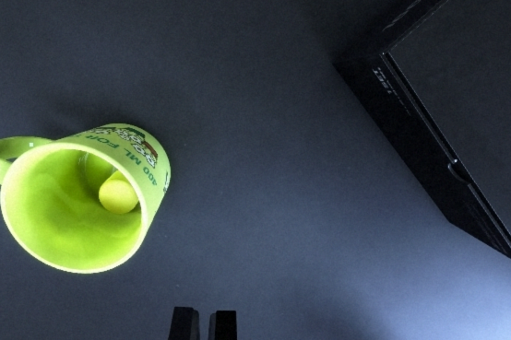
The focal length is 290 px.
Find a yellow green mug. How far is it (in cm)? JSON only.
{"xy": [72, 207], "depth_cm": 23.1}
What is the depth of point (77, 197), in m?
0.244
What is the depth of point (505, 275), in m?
0.313
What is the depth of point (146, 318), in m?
0.319
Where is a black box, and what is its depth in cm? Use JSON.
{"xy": [467, 209], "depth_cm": 22.7}
